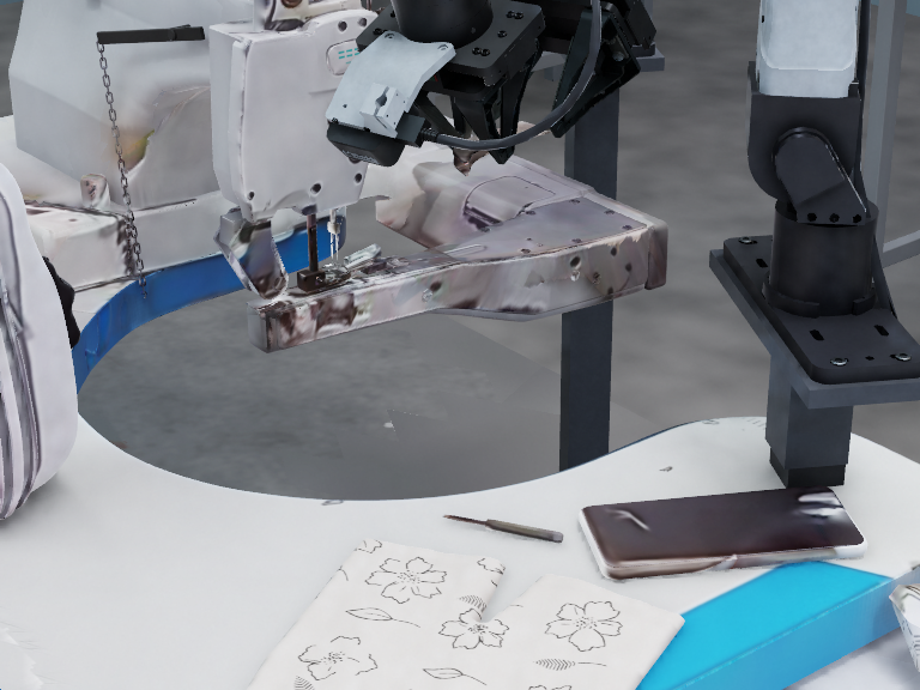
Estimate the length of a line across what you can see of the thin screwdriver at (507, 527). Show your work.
Physical size ≈ 7.9 cm
Edges: (442, 515), (563, 538)
Size in the image = sqrt((563 - 442)^2 + (538 - 515)^2) = 123 px
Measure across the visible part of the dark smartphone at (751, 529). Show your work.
Physical size ≈ 16.4 cm
Edges: (589, 544), (852, 520)
Size in the image = sqrt((852 - 589)^2 + (544 - 520)^2) = 264 px
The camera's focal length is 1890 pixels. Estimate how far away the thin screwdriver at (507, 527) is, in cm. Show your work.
Distance from the camera = focal length * physical size / size in the image = 1890 * 7.9 / 123 = 121.4 cm
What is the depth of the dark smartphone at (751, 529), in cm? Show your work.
Distance from the camera = focal length * physical size / size in the image = 1890 * 16.4 / 264 = 117.4 cm
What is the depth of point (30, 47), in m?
1.600
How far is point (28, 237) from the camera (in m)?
1.122
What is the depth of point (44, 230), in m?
1.475
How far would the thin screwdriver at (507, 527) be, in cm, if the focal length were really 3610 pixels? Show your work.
Distance from the camera = focal length * physical size / size in the image = 3610 * 7.9 / 123 = 231.9 cm
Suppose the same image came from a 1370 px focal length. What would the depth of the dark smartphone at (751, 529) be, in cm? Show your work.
Distance from the camera = focal length * physical size / size in the image = 1370 * 16.4 / 264 = 85.1 cm
